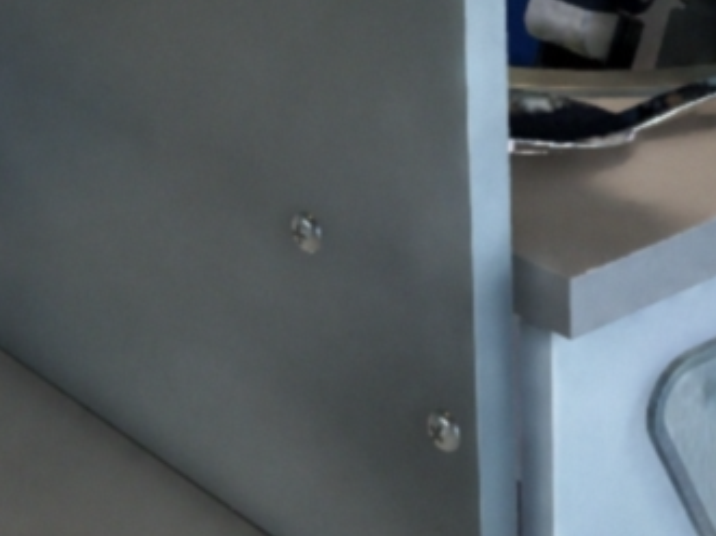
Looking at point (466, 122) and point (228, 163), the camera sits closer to point (466, 122).
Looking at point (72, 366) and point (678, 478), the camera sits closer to point (678, 478).
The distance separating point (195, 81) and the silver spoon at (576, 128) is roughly 7.5cm.
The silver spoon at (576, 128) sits 37.5cm from the camera.
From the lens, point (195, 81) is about 37.7cm away.
